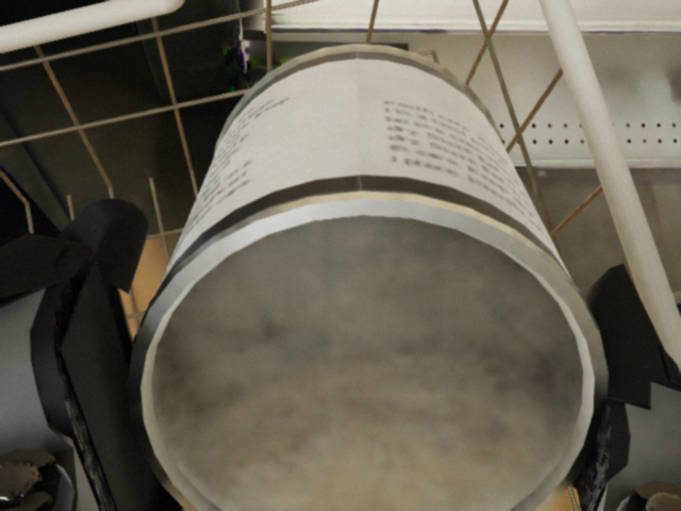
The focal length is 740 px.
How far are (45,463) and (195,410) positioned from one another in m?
0.031

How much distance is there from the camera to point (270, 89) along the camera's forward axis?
0.146 metres

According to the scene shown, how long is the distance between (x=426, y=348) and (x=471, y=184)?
2.3 centimetres

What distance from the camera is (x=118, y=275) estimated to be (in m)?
0.101

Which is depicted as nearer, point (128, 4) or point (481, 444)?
point (481, 444)

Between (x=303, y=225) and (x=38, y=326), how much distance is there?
0.109ft

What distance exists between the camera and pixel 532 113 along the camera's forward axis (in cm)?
29.7

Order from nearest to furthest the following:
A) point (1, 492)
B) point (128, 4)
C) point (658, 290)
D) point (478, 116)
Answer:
point (1, 492) → point (478, 116) → point (658, 290) → point (128, 4)

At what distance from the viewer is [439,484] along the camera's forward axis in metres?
0.114

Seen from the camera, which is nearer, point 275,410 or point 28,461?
point 28,461

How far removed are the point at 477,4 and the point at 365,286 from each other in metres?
0.263

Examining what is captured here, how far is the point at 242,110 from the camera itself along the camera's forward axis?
0.503 ft

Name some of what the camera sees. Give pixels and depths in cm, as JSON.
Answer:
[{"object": "white wire basket", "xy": [592, 127], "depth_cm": 25.3}]

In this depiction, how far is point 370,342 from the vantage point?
3.97 inches

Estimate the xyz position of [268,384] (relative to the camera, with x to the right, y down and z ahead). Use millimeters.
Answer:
(-10, 18, 105)

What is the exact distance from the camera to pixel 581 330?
97mm

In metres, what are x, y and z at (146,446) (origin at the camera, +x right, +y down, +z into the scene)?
(-0.028, 0.028, 0.108)

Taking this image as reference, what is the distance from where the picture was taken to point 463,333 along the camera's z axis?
0.328 feet
